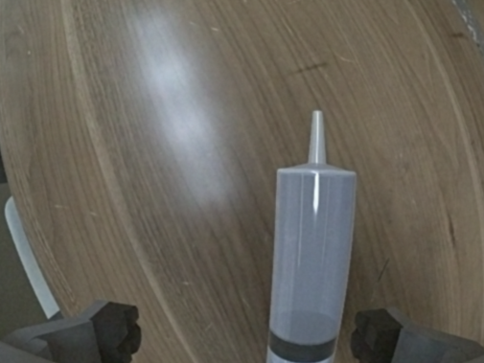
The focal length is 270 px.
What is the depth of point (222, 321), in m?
0.196
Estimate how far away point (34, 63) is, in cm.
16.8
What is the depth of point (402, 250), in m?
0.187
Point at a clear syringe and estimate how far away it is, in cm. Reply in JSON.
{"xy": [308, 215], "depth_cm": 13.7}
